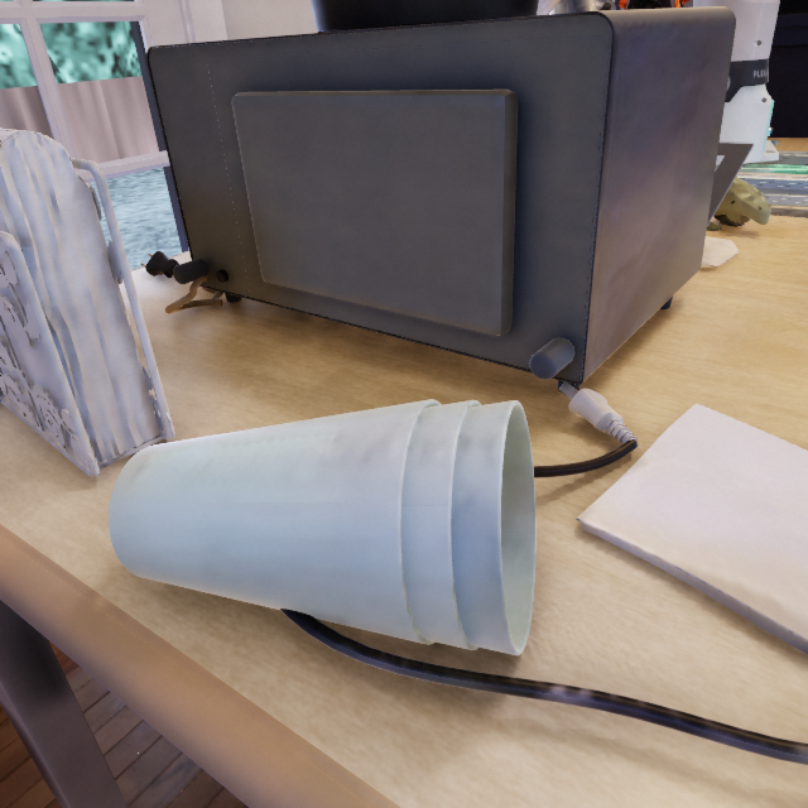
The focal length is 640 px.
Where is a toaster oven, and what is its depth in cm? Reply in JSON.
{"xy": [405, 193], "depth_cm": 36.9}
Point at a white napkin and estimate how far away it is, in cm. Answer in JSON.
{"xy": [717, 525], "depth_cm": 28.1}
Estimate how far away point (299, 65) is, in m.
0.395
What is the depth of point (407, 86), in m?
0.356
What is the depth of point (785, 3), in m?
1.357
